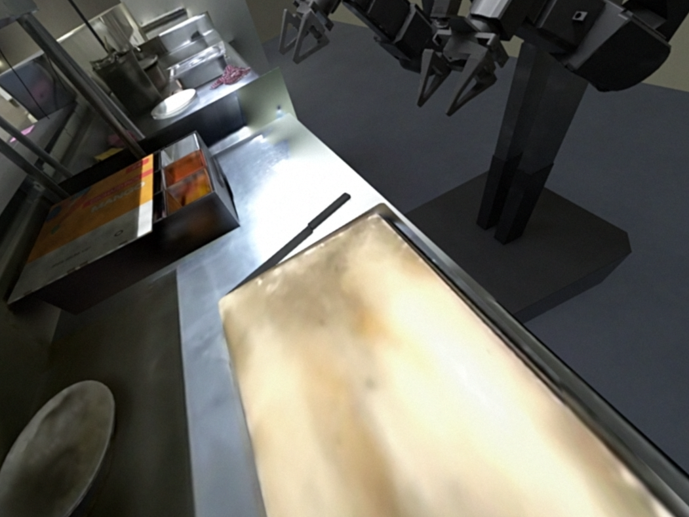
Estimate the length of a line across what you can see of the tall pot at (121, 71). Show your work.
True span ~ 18.4 cm
Edges: (114, 95), (146, 74)
Apparent span = sqrt((146 - 114)**2 + (95 - 74)**2) = 38 px
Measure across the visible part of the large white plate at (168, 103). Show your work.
True span ~ 22.4 cm
Edges: (151, 114), (195, 92)
Apparent span = sqrt((195 - 151)**2 + (114 - 92)**2) = 49 px
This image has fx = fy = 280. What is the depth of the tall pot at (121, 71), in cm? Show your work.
Depth = focal length * true span / apparent span = 280 * 18.4 / 38 = 135.6 cm
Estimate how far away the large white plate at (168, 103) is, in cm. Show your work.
Depth = focal length * true span / apparent span = 280 * 22.4 / 49 = 128.0 cm
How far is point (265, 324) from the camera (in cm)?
39.2
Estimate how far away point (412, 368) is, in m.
0.303
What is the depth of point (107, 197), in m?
0.652
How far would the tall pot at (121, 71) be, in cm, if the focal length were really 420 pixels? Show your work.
Depth = focal length * true span / apparent span = 420 * 18.4 / 38 = 203.4 cm
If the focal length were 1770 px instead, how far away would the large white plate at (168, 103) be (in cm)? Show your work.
Depth = focal length * true span / apparent span = 1770 * 22.4 / 49 = 809.1 cm
